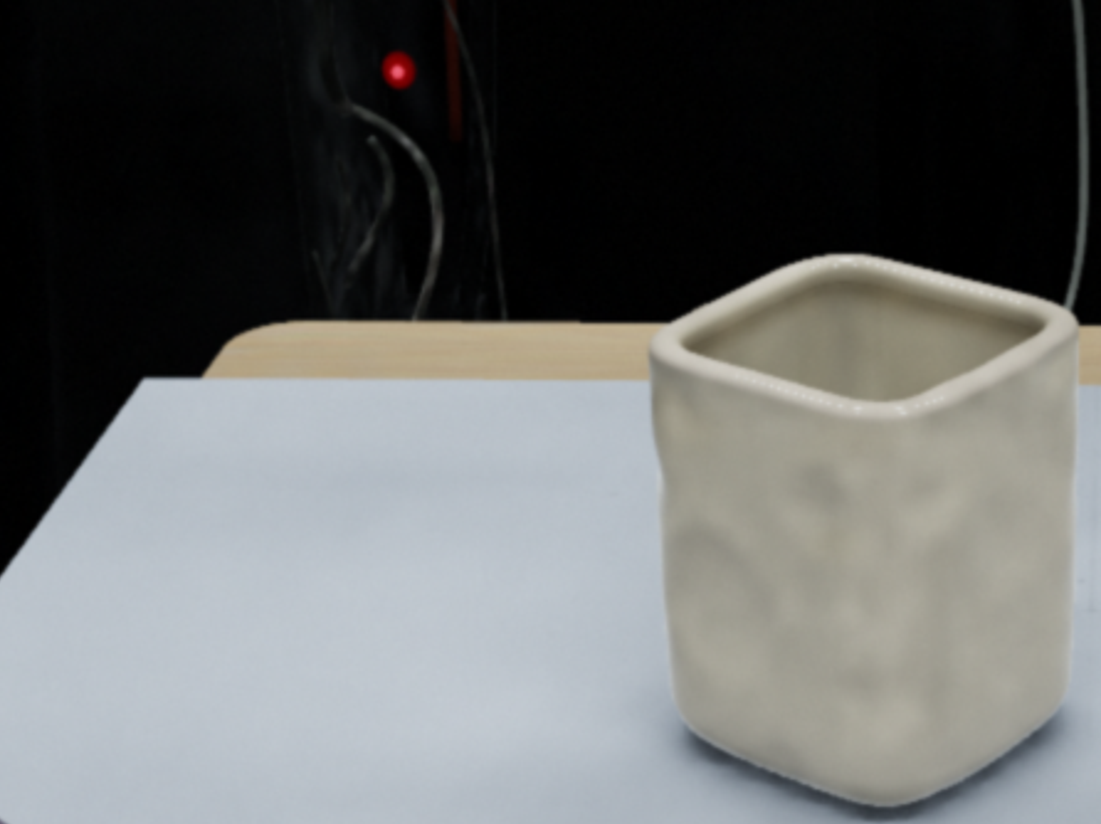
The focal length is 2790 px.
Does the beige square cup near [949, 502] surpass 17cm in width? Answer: No.
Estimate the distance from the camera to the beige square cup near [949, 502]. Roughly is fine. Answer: 62cm.
